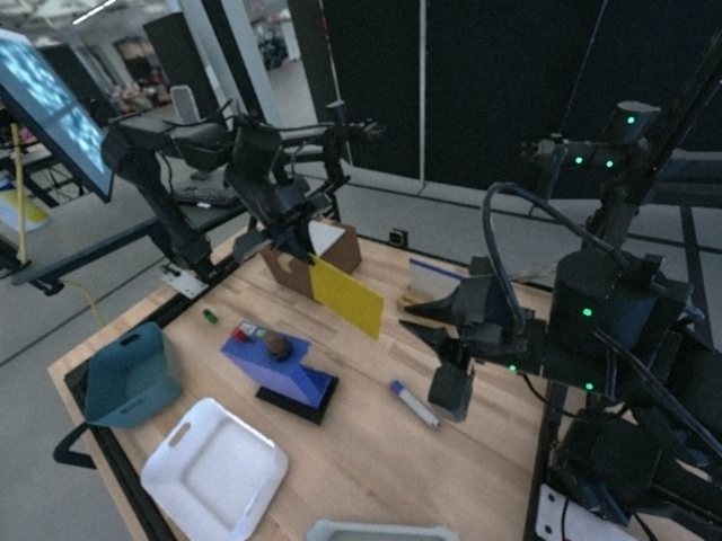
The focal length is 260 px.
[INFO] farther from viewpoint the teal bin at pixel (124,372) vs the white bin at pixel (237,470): The teal bin.
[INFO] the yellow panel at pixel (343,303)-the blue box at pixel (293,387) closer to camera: The blue box.
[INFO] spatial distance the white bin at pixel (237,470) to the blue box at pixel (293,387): 19.9 cm.
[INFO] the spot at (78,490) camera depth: 124.7 cm.
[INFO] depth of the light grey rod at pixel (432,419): 43.9 cm.
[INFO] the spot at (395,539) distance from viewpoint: 35.8 cm.
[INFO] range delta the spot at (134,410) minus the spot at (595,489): 23.1 cm.
